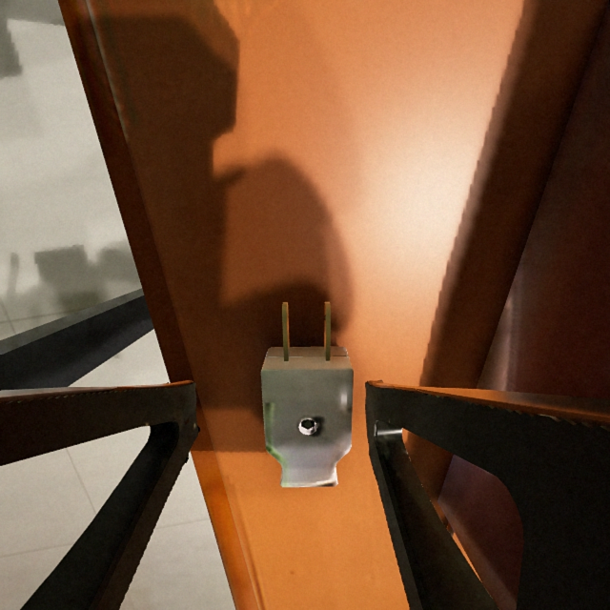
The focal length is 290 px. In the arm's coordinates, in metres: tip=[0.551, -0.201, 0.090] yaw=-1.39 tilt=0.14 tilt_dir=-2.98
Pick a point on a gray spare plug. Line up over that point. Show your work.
Gray spare plug: pixel (292, 351)
Where the gripper would land: (282, 395)
Gap right in the picture ≈ 0.003 m
Gap up in the picture ≈ 0.012 m
Picture right, in the arm's axes = (cos(yaw), sin(yaw)) = (cos(-1.39), sin(-1.39)) = (0.180, -0.984)
Picture up, in the arm's axes = (-sin(yaw), cos(yaw)) = (0.984, 0.180)
Move = gap right × picture right + gap up × picture up = 0.003 × (0.180, -0.984) + 0.012 × (0.984, 0.180) = (0.012, -0.001) m
New position = tip + move = (0.551, -0.201) + (0.012, -0.001) = (0.563, -0.202) m
Length of the move = √(0.012² + (-0.001)²) = 0.012 m
Lined up before moving (within 0.02 m)? 0.012 < 0.02, so yes
